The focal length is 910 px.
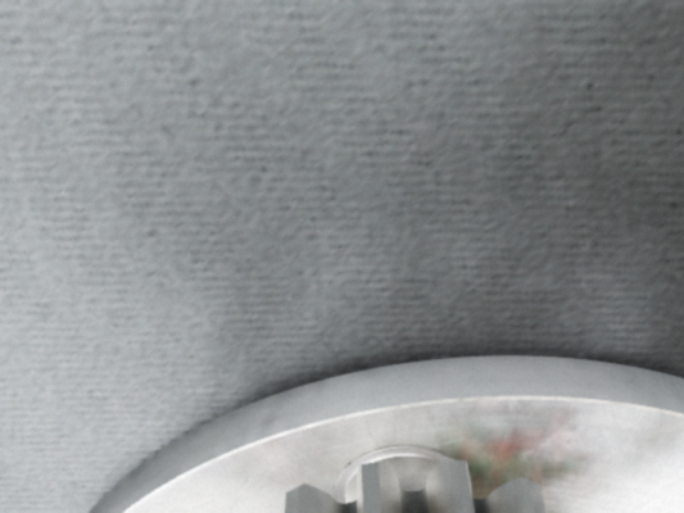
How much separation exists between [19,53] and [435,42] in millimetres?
41

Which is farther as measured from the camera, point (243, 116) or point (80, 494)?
point (80, 494)

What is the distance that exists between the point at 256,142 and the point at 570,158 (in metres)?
0.034

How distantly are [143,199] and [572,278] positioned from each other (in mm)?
50

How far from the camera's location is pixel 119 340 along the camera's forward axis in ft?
0.367

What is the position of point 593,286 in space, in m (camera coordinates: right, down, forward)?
(0.030, 0.004, 0.108)

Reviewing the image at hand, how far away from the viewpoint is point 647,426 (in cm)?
11.0

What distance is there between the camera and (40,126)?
9.5 centimetres

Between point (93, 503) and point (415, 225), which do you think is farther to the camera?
point (93, 503)

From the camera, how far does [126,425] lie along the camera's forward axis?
12.0 cm

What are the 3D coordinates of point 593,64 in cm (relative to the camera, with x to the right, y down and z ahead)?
(2.5, -1.9, 9.1)

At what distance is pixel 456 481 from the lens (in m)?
0.090

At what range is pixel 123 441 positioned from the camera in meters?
0.122

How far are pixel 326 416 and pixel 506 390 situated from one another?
0.071ft

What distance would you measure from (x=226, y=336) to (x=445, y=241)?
29 millimetres

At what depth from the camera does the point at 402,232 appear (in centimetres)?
10.3

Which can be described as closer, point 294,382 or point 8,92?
point 8,92

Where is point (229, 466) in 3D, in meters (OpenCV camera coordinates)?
(-0.014, 0.026, 0.113)

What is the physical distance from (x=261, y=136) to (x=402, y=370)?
3.5 centimetres

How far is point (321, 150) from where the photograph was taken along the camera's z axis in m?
0.097

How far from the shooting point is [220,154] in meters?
0.097
